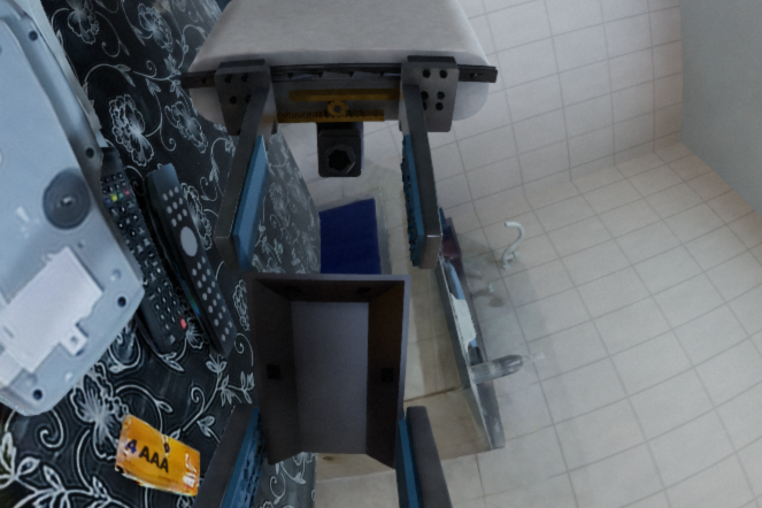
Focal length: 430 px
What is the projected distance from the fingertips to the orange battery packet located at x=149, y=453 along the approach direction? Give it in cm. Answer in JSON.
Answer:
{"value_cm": 9.6}
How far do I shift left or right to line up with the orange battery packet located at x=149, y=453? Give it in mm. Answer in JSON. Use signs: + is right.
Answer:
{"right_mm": -135}
